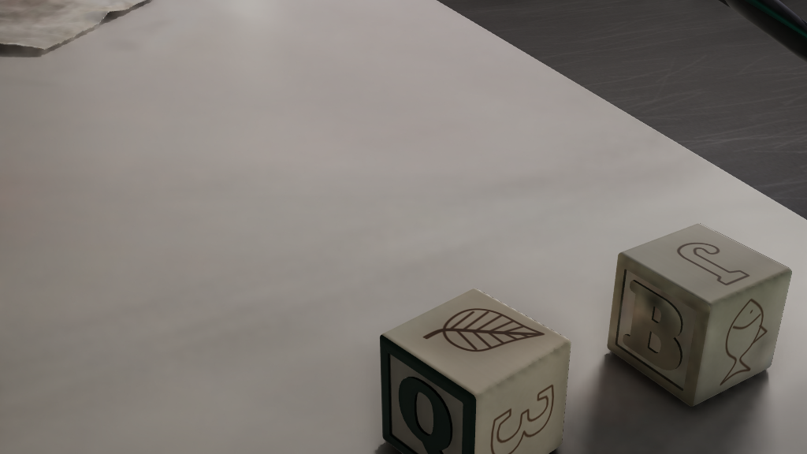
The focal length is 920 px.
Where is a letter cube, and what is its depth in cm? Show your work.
Pixel: (690, 304)
Endpoints: (615, 274), (773, 354)
Span in the image = √((773 - 615)² + (354 - 274)²) = 177 px
Actual span ≈ 4.5 cm
Depth = focal length × actual span / span in the image = 920 × 4.5 / 177 = 23.4 cm
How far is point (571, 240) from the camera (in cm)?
30.3
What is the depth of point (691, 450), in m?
0.214
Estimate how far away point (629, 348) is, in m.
0.241
